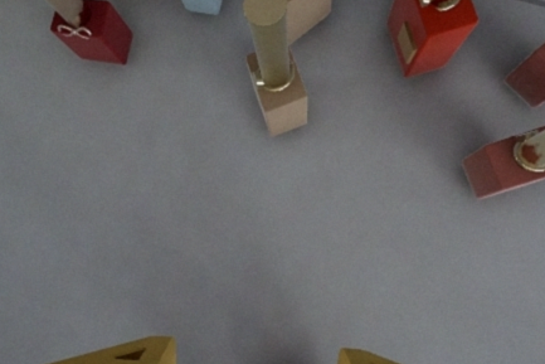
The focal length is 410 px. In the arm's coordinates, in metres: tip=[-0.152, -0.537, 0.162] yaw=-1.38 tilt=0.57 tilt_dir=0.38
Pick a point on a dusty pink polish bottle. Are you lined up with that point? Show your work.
Dusty pink polish bottle: at (496, 178)
Spot straight below the gripper: (284, 301)
Offset right in the picture ≈ 0.089 m
Offset up in the picture ≈ 0.061 m
Picture right, in the arm's axes = (cos(yaw), sin(yaw)) = (cos(-1.38), sin(-1.38)) = (0.190, -0.982)
Picture up, in the arm's axes = (-sin(yaw), cos(yaw)) = (0.982, 0.190)
Move = offset right × picture right + offset up × picture up = 0.089 × (0.190, -0.982) + 0.061 × (0.982, 0.190) = (0.077, -0.076) m
Goal = tip + move = (-0.152, -0.537) + (0.077, -0.076) = (-0.075, -0.613) m
Distance to move = √(0.077² + (-0.076)²) = 0.108 m
Lined up (within 0.02 m)? 0.108 ≥ 0.02, so no
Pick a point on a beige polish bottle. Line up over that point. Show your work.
Beige polish bottle: at (285, 111)
Spot straight below the gripper: (284, 301)
Offset right in the picture ≈ -0.003 m
Offset up in the picture ≈ 0.091 m
Picture right, in the arm's axes = (cos(yaw), sin(yaw)) = (cos(-1.38), sin(-1.38)) = (0.190, -0.982)
Picture up, in the arm's axes = (-sin(yaw), cos(yaw)) = (0.982, 0.190)
Move = offset right × picture right + offset up × picture up = -0.003 × (0.190, -0.982) + 0.091 × (0.982, 0.190) = (0.089, 0.020) m
Goal = tip + move = (-0.152, -0.537) + (0.089, 0.020) = (-0.063, -0.517) m
Distance to move = √(0.089² + 0.020²) = 0.091 m
Lined up already (within 0.02 m)? 0.091 ≥ 0.02, so no
